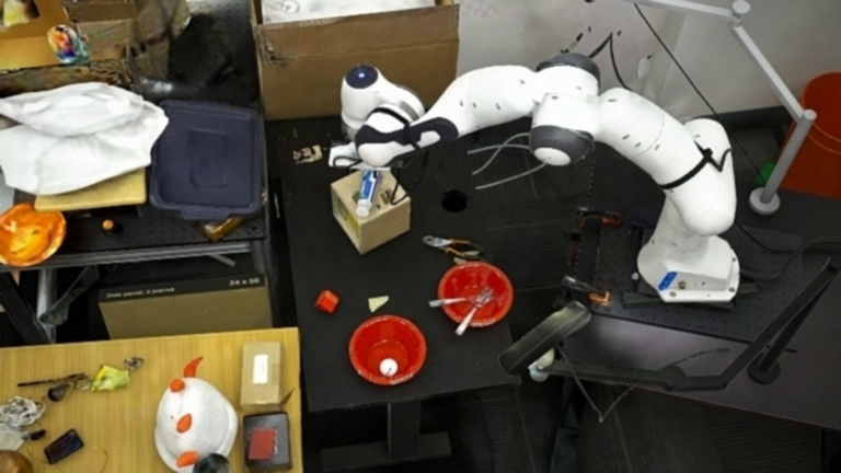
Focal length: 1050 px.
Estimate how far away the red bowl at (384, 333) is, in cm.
241.8
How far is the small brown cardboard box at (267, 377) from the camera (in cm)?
242.0
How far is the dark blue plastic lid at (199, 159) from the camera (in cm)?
252.4
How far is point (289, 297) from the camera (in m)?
3.372
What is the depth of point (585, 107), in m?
1.913
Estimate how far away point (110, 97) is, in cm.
243.5
